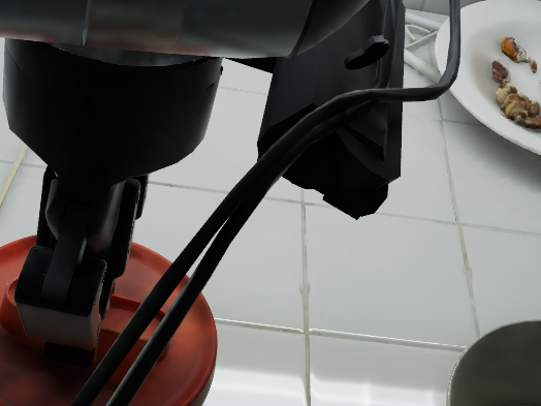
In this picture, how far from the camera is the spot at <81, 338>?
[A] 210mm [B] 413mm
B
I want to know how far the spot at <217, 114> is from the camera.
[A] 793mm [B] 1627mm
A
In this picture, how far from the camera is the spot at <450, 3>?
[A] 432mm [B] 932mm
A
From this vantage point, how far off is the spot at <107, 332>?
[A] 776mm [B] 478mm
B
